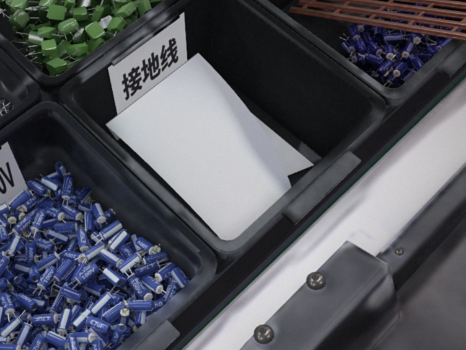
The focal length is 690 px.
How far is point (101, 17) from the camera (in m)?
0.38
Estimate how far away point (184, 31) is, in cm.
38.4
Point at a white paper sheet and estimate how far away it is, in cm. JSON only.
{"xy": [181, 139], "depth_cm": 34.9}
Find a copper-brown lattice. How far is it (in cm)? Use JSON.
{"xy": [429, 8], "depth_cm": 38.1}
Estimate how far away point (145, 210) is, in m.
0.32
